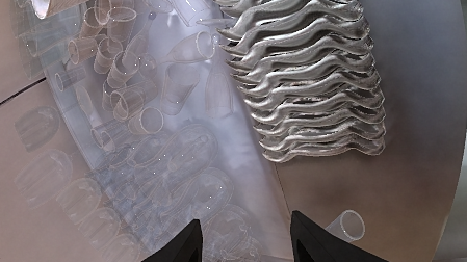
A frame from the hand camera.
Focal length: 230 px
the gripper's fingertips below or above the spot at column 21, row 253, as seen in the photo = above
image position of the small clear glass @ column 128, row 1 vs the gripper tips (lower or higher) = higher
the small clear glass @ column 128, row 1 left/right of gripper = left
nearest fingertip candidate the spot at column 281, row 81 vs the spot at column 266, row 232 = the spot at column 281, row 81
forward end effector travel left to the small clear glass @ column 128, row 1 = 124 millimetres
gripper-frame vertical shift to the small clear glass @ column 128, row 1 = 142 millimetres up
